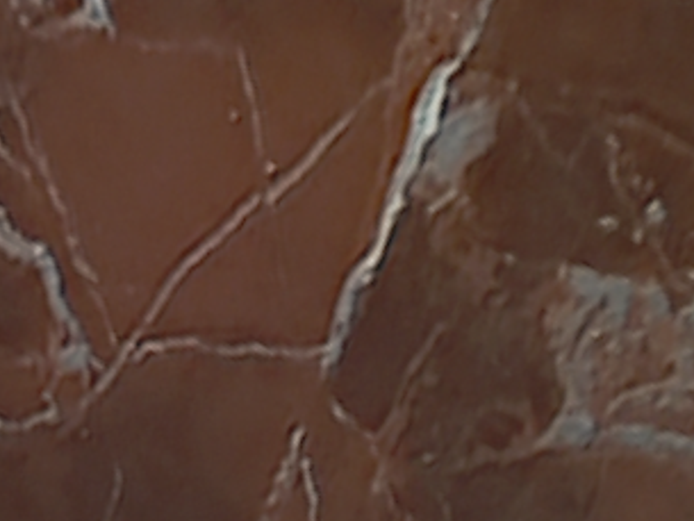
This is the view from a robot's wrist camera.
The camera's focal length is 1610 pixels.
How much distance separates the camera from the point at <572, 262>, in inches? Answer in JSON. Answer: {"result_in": 7.9}
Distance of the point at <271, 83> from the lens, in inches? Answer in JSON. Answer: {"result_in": 8.0}
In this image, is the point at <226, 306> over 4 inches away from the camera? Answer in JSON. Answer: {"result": true}
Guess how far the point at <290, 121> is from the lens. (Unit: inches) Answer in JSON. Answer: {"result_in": 8.0}
